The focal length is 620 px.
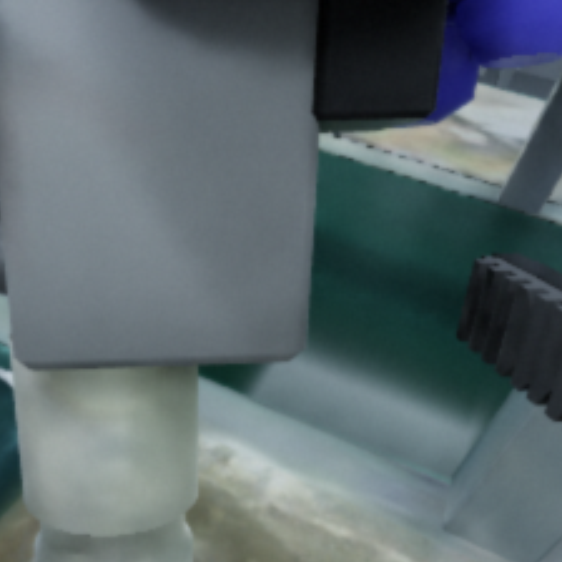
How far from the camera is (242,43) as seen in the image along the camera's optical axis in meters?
0.084

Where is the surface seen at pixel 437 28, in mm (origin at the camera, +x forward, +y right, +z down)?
(89, 17, -29)

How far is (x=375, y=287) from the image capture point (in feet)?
1.459

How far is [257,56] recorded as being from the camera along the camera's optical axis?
0.278ft

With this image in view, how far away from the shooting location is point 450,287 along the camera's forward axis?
1.541 feet

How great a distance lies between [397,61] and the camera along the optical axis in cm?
8.8

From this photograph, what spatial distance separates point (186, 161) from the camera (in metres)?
0.084

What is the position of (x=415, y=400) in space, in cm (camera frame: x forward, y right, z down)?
(35.1, 6.9, 6.6)

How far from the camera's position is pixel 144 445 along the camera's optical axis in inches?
3.60

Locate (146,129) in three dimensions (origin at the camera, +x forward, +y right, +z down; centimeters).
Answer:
(8.2, -1.8, -1.9)

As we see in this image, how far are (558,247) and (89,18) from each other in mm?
544

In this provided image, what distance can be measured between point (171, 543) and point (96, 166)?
0.063 metres

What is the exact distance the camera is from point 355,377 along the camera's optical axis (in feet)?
1.161

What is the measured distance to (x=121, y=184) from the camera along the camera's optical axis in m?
0.082
